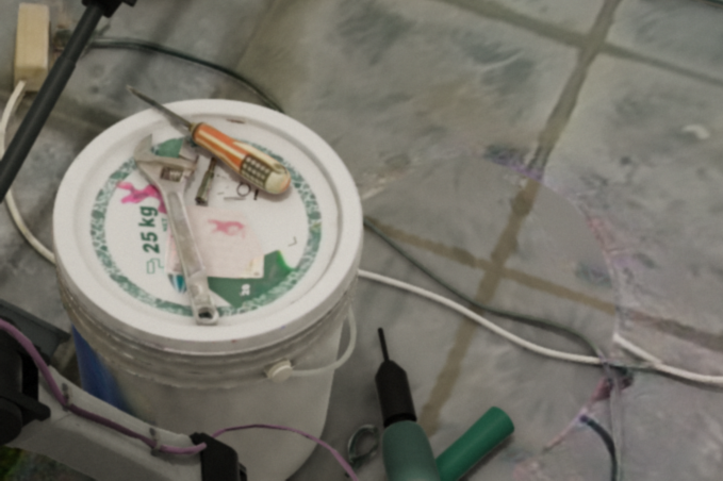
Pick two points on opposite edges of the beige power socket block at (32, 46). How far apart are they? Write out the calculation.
Physical span ~ 11.7 cm
Edge pixels: (28, 93), (36, 3)
Apparent span = sqrt((36 - 28)**2 + (93 - 3)**2) = 90 px
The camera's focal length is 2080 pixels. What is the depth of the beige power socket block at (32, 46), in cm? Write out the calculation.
Distance from the camera = focal length * physical span / apparent span = 2080 * 11.7 / 90 = 270.4 cm
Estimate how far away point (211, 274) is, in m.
2.033
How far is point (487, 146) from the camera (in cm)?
258.8
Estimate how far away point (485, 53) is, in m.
2.686
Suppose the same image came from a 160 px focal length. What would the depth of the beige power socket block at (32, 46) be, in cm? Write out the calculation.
Distance from the camera = focal length * physical span / apparent span = 160 * 11.7 / 90 = 20.8 cm
